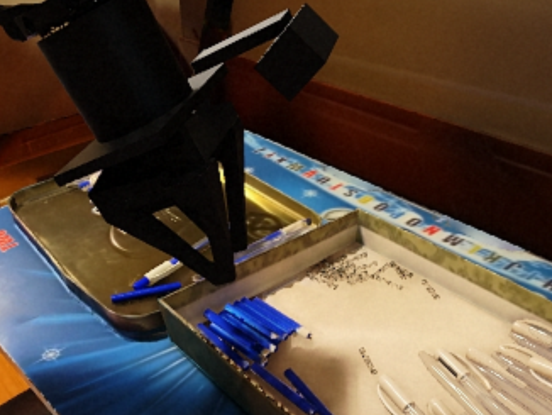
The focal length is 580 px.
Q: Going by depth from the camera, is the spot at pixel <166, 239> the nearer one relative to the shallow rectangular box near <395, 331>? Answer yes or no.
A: Yes
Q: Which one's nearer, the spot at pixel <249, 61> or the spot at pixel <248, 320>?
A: The spot at pixel <248, 320>
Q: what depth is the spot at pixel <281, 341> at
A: About 16.3 inches
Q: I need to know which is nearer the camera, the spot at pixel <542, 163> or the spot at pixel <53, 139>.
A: The spot at pixel <542, 163>
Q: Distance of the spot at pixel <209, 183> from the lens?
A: About 11.2 inches
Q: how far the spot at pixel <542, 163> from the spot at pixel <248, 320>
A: About 25.6 inches
